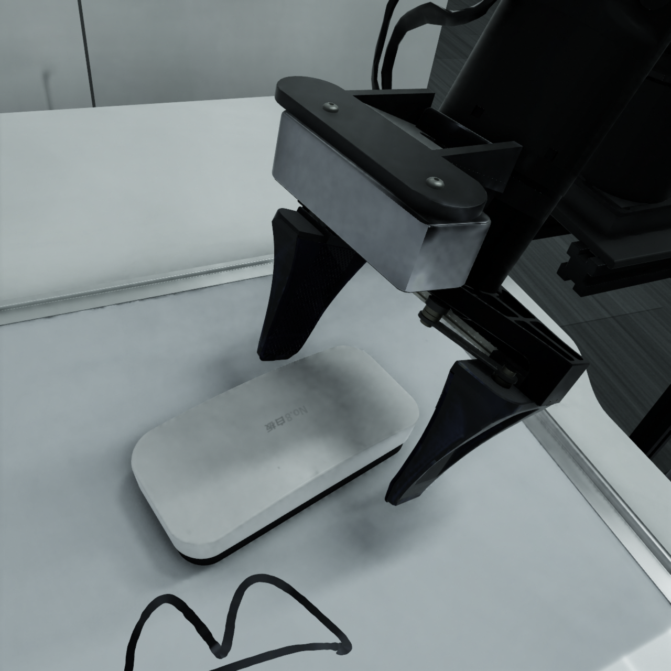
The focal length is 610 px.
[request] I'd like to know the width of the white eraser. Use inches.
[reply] Around 2.5 inches, I'd say.
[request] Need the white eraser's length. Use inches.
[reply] 5.0 inches end to end.
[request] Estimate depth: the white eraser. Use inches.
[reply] 9.6 inches from the camera.
